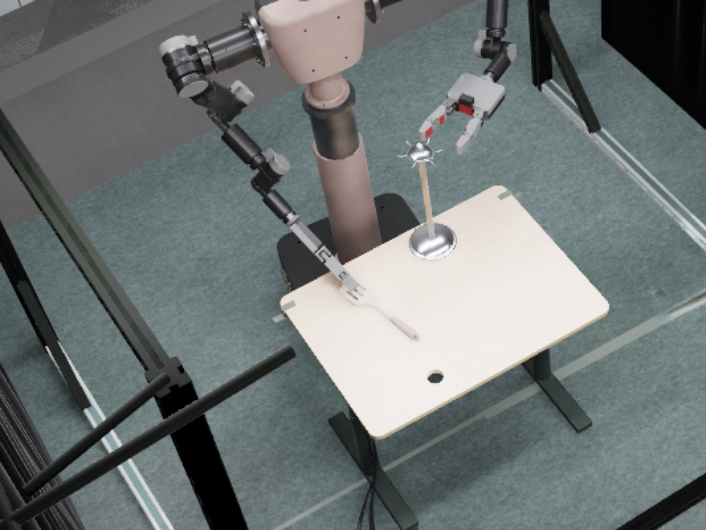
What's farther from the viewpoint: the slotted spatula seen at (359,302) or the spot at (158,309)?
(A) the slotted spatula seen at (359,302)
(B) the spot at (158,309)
B
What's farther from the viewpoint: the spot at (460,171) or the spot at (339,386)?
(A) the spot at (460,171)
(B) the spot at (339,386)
A
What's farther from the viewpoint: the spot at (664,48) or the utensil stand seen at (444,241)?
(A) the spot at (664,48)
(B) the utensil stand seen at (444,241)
A
